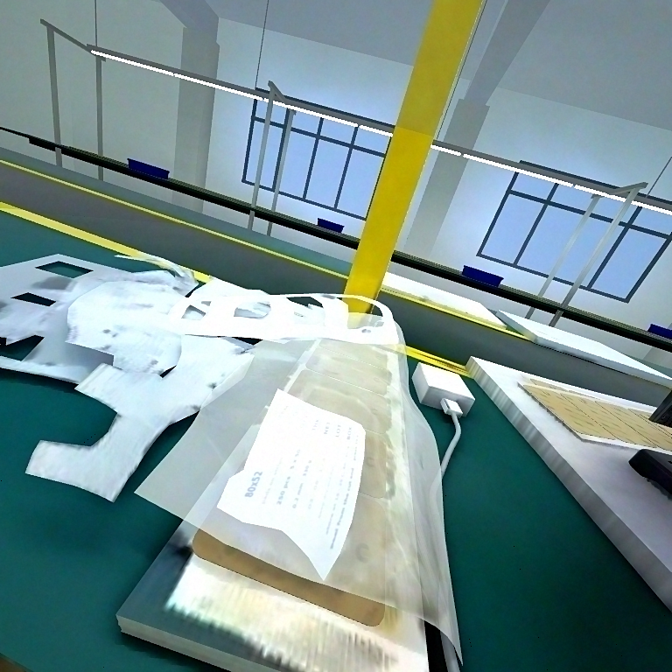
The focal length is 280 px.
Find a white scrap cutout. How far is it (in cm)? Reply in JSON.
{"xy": [143, 423], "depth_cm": 15.0}
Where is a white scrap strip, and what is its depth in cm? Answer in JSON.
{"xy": [225, 320], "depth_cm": 25.6}
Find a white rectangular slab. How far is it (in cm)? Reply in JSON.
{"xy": [588, 348], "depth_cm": 77.9}
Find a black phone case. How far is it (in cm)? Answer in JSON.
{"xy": [650, 470], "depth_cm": 23.3}
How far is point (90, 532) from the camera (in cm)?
11.3
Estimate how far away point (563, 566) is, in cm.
16.1
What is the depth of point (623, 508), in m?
0.196
